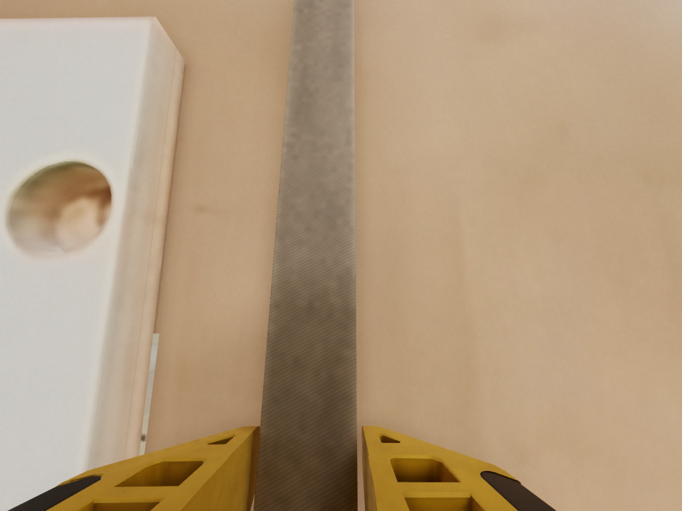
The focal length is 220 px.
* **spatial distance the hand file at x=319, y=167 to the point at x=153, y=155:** 7.1 cm
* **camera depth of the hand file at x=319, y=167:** 7.6 cm
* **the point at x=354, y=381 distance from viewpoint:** 6.1 cm
